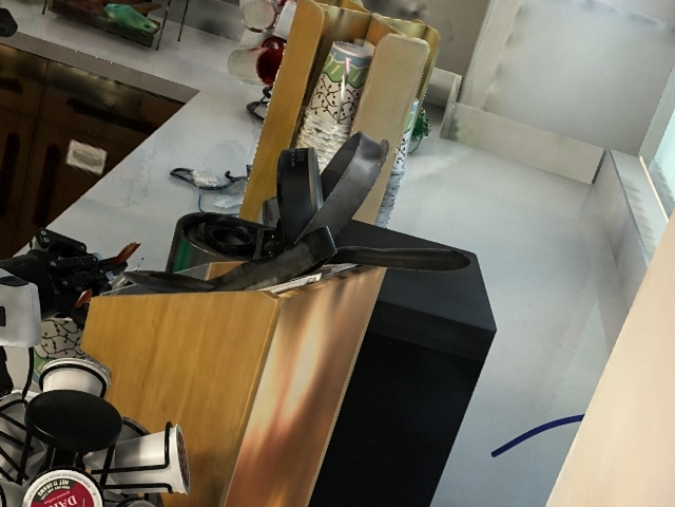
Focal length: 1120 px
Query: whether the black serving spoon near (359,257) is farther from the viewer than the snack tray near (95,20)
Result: nope
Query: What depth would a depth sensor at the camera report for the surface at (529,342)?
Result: 193 cm
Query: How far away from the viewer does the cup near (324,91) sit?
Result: 167 cm
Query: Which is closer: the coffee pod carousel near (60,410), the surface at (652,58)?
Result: the coffee pod carousel near (60,410)
